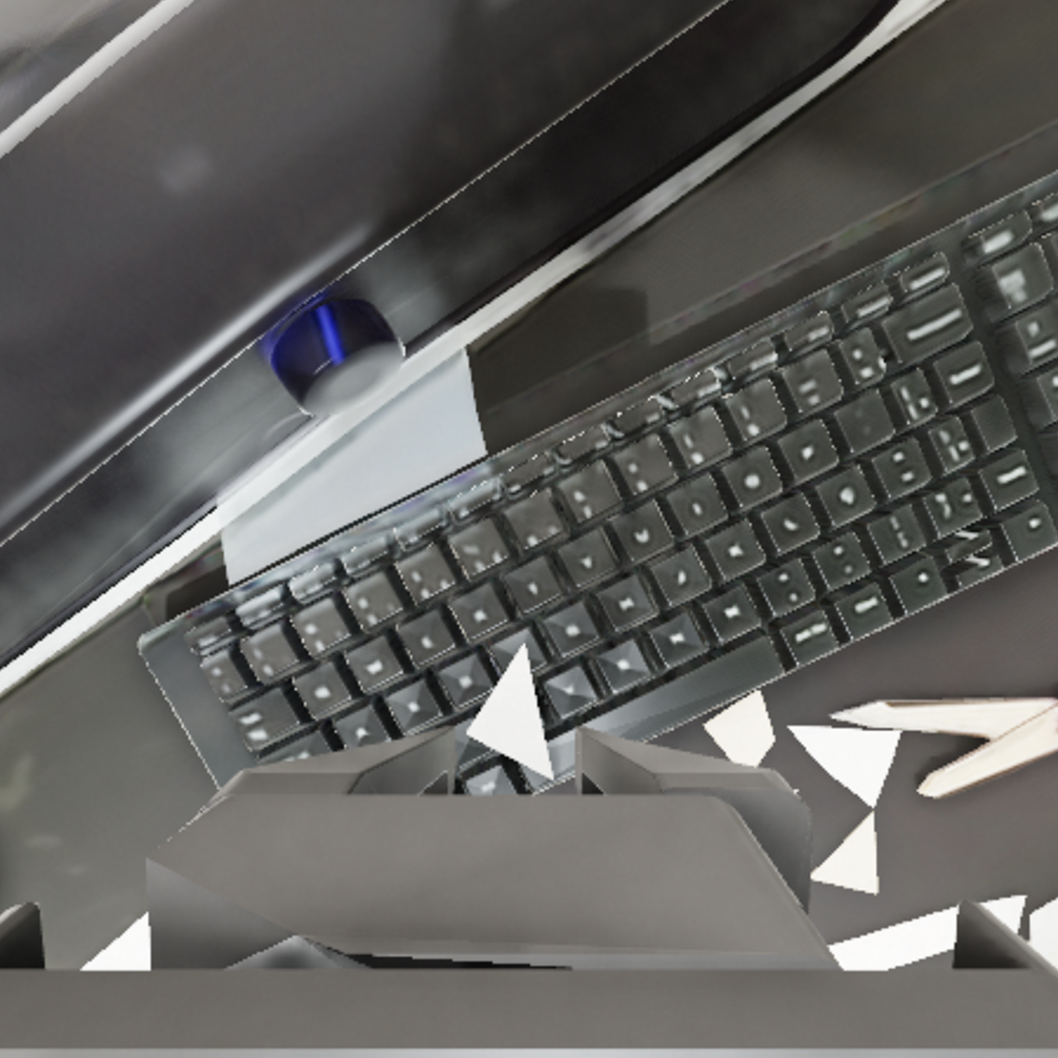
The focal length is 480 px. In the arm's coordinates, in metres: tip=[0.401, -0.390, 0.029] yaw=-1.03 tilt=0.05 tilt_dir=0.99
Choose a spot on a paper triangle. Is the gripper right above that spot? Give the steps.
Paper triangle: pixel (519, 731)
Where the gripper would land: (516, 731)
Gap right in the image ≈ 0.001 m
Gap up in the image ≈ -0.001 m
Image right, in the arm's axes = (cos(yaw), sin(yaw)) = (cos(-1.03), sin(-1.03)) = (0.515, -0.857)
Image up, in the arm's axes = (-sin(yaw), cos(yaw)) = (0.857, 0.515)
Move = gap right · image right + gap up · image up = 0.001 · (0.515, -0.857) + (-0.001) · (0.857, 0.515) = (0.000, -0.001) m
New position = tip + move = (0.401, -0.390) + (0.000, -0.001) = (0.401, -0.391) m
Distance to move = √(0.000² + (-0.001)²) = 0.001 m
Lined up (within 0.02 m)? 0.001 < 0.02, so yes
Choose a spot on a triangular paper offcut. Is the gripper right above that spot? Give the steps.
Triangular paper offcut: pixel (851, 854)
Where the gripper would land: (516, 731)
Gap right in the image ≈ 0.116 m
Gap up in the image ≈ -0.049 m
Image right, in the arm's axes = (cos(yaw), sin(yaw)) = (cos(-1.03), sin(-1.03)) = (0.515, -0.857)
Image up, in the arm's axes = (-sin(yaw), cos(yaw)) = (0.857, 0.515)
Move = gap right · image right + gap up · image up = 0.116 · (0.515, -0.857) + (-0.049) · (0.857, 0.515) = (0.018, -0.125) m
New position = tip + move = (0.401, -0.390) + (0.018, -0.125) = (0.419, -0.515) m
Distance to move = √(0.018² + (-0.125)²) = 0.126 m
Lined up (within 0.02 m)? 0.126 ≥ 0.02, so no
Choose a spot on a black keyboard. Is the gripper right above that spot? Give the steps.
Black keyboard: pixel (404, 625)
Where the gripper would land: (516, 731)
Gap right in the image ≈ -0.035 m
Gap up in the image ≈ 0.034 m
Image right, in the arm's axes = (cos(yaw), sin(yaw)) = (cos(-1.03), sin(-1.03)) = (0.515, -0.857)
Image up, in the arm's axes = (-sin(yaw), cos(yaw)) = (0.857, 0.515)
Move = gap right · image right + gap up · image up = -0.035 · (0.515, -0.857) + 0.034 · (0.857, 0.515) = (0.011, 0.048) m
New position = tip + move = (0.401, -0.390) + (0.011, 0.048) = (0.412, -0.342) m
Distance to move = √(0.011² + 0.048²) = 0.049 m
Lined up (within 0.02 m)? 0.049 ≥ 0.02, so no
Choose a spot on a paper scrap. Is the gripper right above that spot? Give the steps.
Paper scrap: pixel (863, 762)
Where the gripper would land: (516, 731)
Gap right in the image ≈ 0.119 m
Gap up in the image ≈ -0.017 m
Image right, in the arm's axes = (cos(yaw), sin(yaw)) = (cos(-1.03), sin(-1.03)) = (0.515, -0.857)
Image up, in the arm's axes = (-sin(yaw), cos(yaw)) = (0.857, 0.515)
Move = gap right · image right + gap up · image up = 0.119 · (0.515, -0.857) + (-0.017) · (0.857, 0.515) = (0.047, -0.111) m
New position = tip + move = (0.401, -0.390) + (0.047, -0.111) = (0.448, -0.501) m
Distance to move = √(0.047² + (-0.111)²) = 0.121 m
Lined up (within 0.02 m)? 0.121 ≥ 0.02, so no
